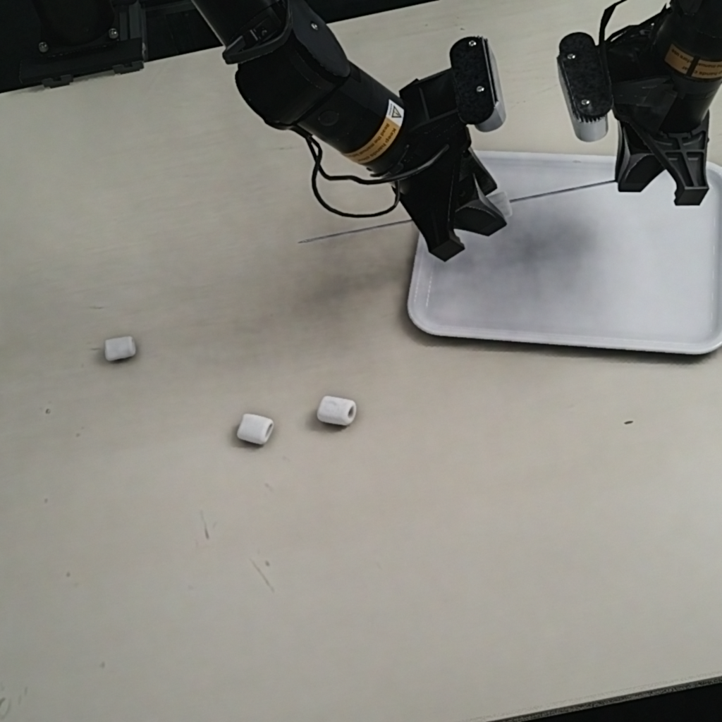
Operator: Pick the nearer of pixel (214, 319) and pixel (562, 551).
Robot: Pixel (562, 551).
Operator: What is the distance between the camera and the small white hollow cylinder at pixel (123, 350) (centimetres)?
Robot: Approximately 98.9cm.
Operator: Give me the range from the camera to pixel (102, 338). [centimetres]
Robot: Approximately 101.5cm.
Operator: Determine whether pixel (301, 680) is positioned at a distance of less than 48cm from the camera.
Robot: Nope.
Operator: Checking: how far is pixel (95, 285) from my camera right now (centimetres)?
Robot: Approximately 104.5cm.
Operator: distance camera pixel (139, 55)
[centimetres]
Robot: Approximately 116.2cm.
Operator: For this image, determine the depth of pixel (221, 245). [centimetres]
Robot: Approximately 105.0cm.
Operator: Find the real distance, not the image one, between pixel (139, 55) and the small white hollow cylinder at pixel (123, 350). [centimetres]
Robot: Approximately 34.0cm.
